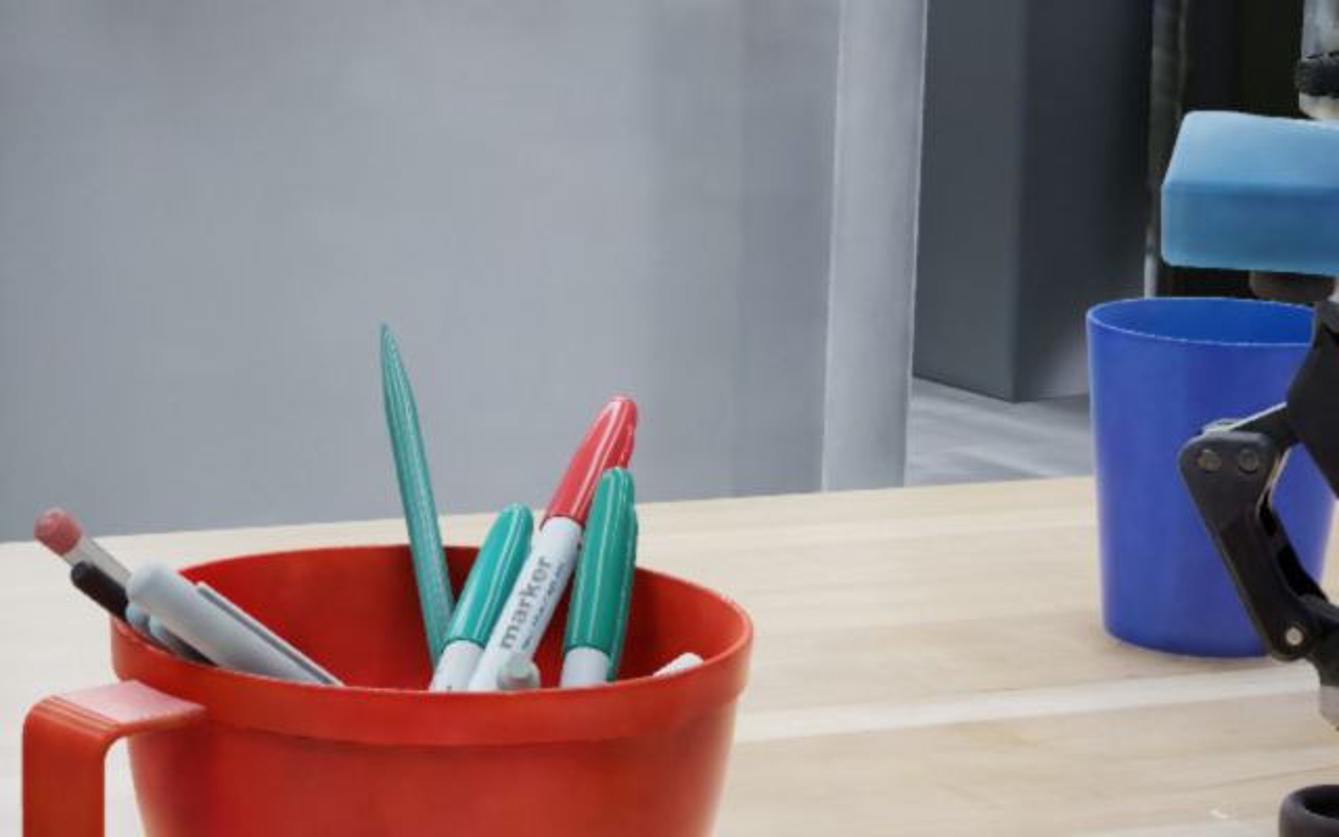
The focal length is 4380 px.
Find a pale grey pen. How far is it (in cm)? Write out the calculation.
Position in the image: (216, 628)
Edge pixels: (215, 661), (247, 615)
Size in the image = √((247 - 215)² + (661 - 615)²) = 56 px
True size ≈ 1.1 cm
Distance = focal length · true size / size in the image = 4380 · 1.1 / 56 = 86.0 cm
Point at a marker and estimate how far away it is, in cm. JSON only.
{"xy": [511, 637], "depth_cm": 97.2}
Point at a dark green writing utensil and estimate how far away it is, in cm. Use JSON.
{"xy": [400, 398], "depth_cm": 104.0}
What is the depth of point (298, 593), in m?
1.011
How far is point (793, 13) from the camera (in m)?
2.345
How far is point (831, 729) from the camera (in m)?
1.184
